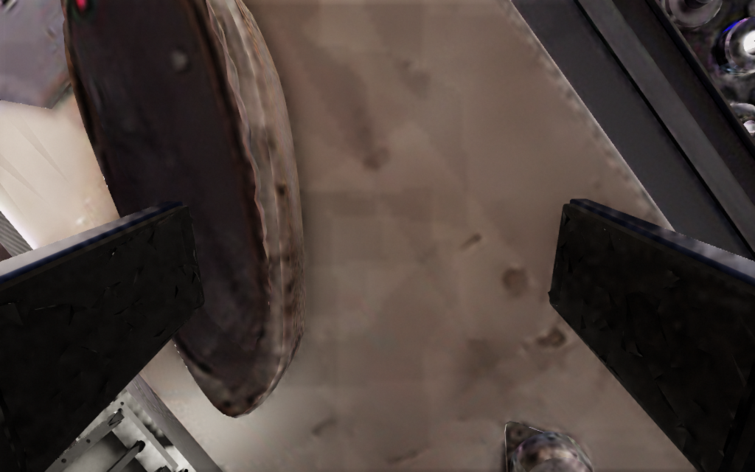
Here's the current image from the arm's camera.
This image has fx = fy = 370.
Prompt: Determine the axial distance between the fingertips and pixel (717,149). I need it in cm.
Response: 7.9 cm

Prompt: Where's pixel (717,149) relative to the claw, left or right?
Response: right

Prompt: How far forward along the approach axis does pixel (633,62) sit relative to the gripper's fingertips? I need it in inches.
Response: 3.1 in

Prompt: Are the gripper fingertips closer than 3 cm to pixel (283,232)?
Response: no

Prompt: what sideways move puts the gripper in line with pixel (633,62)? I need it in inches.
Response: 3.9 in right

